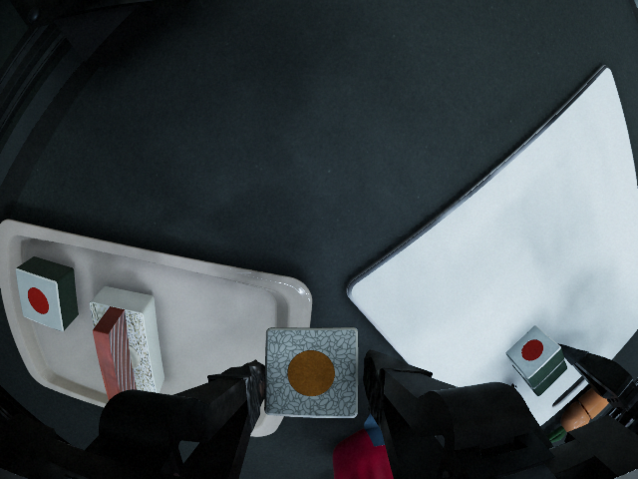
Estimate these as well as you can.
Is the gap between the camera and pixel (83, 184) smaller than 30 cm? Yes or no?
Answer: Yes
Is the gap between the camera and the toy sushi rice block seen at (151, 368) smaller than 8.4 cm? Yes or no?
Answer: No
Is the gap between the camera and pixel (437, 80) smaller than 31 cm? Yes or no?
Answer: Yes
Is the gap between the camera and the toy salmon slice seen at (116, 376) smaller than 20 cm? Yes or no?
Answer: Yes
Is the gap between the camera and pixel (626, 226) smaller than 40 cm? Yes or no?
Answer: Yes
